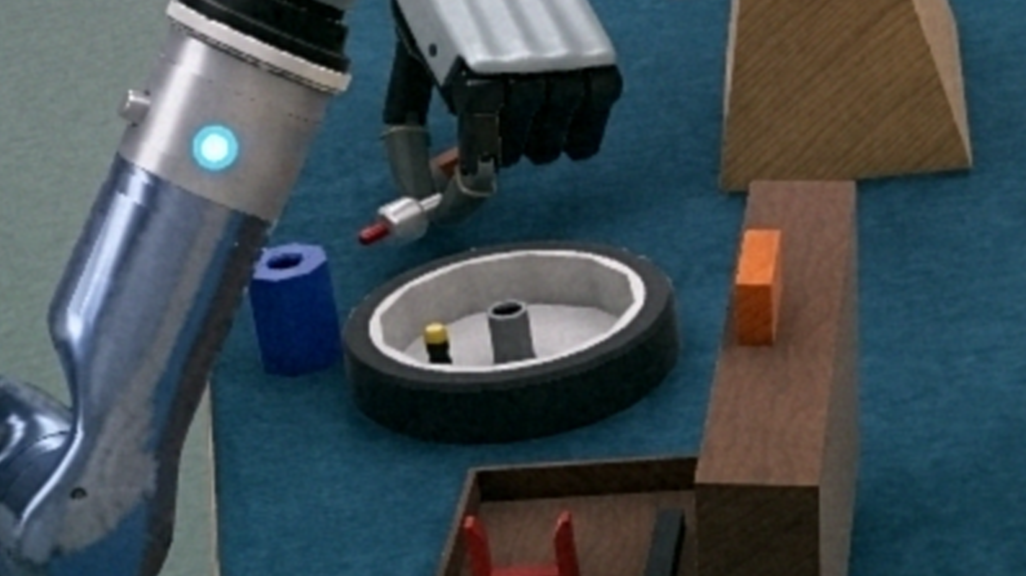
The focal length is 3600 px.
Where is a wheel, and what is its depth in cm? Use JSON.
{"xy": [440, 383], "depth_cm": 144.6}
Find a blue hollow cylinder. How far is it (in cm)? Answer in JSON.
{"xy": [285, 321], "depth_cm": 152.8}
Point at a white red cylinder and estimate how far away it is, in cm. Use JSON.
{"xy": [404, 218], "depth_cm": 161.4}
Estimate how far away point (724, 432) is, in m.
1.147
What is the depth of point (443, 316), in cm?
155.3
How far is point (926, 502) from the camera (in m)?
1.355
